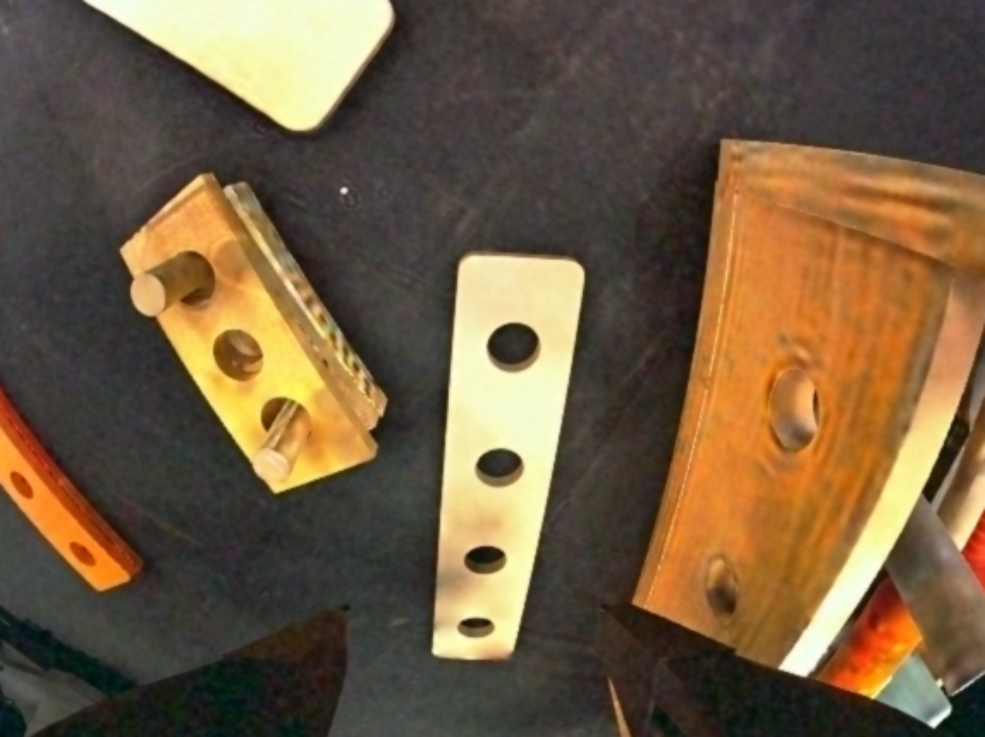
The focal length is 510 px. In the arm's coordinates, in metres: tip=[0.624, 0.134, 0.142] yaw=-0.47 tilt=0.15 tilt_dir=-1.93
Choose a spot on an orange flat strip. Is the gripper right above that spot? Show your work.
Orange flat strip: at (128, 552)
Where the gripper would land: (472, 495)
Error right in the image: about -0.132 m
Error up in the image: about -0.041 m
Image right, in the arm's axes = (cos(yaw), sin(yaw)) = (cos(-0.47), sin(-0.47)) = (0.892, -0.453)
Image up, in the arm's axes = (-sin(yaw), cos(yaw)) = (0.453, 0.892)
Move = error right * image right + error up * image up = -0.132 * (0.892, -0.453) + (-0.041) * (0.453, 0.892) = (-0.136, 0.023) m
Goal = tip + move = (0.624, 0.134) + (-0.136, 0.023) = (0.488, 0.157) m
Distance to move = sqrt((-0.136)^2 + 0.023^2) = 0.138 m
Lined up (within 0.02 m)? 0.138 >= 0.02, so no
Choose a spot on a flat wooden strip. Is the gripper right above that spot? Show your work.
Flat wooden strip: at (492, 402)
Where the gripper would land: (472, 495)
Error right in the image: about 0.006 m
Error up in the image: about 0.030 m
Image right, in the arm's axes = (cos(yaw), sin(yaw)) = (cos(-0.47), sin(-0.47)) = (0.892, -0.453)
Image up, in the arm's axes = (-sin(yaw), cos(yaw)) = (0.453, 0.892)
Move = error right * image right + error up * image up = 0.006 * (0.892, -0.453) + 0.030 * (0.453, 0.892) = (0.019, 0.024) m
Goal = tip + move = (0.624, 0.134) + (0.019, 0.024) = (0.643, 0.158) m
Distance to move = sqrt(0.019^2 + 0.024^2) = 0.031 m
Lined up (within 0.02 m)? 0.031 >= 0.02, so no
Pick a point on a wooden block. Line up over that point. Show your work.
Wooden block: at (236, 404)
Where the gripper would land: (472, 495)
Error right in the image: about -0.054 m
Error up in the image: about 0.038 m
Image right, in the arm's axes = (cos(yaw), sin(yaw)) = (cos(-0.47), sin(-0.47)) = (0.892, -0.453)
Image up, in the arm's axes = (-sin(yaw), cos(yaw)) = (0.453, 0.892)
Move = error right * image right + error up * image up = -0.054 * (0.892, -0.453) + 0.038 * (0.453, 0.892) = (-0.031, 0.058) m
Goal = tip + move = (0.624, 0.134) + (-0.031, 0.058) = (0.593, 0.192) m
Distance to move = sqrt((-0.031)^2 + 0.058^2) = 0.066 m
Lined up before moving (within 0.02 m)? 0.066 >= 0.02, so no
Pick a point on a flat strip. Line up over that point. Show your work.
Flat strip: at (102, 569)
Where the gripper would land: (472, 495)
Error right in the image: about -0.144 m
Error up in the image: about -0.046 m
Image right, in the arm's axes = (cos(yaw), sin(yaw)) = (cos(-0.47), sin(-0.47)) = (0.892, -0.453)
Image up, in the arm's axes = (-sin(yaw), cos(yaw)) = (0.453, 0.892)
Move = error right * image right + error up * image up = -0.144 * (0.892, -0.453) + (-0.046) * (0.453, 0.892) = (-0.149, 0.024) m
Goal = tip + move = (0.624, 0.134) + (-0.149, 0.024) = (0.475, 0.158) m
Distance to move = sqrt((-0.149)^2 + 0.024^2) = 0.151 m
Lined up before moving (within 0.02 m)? 0.151 >= 0.02, so no
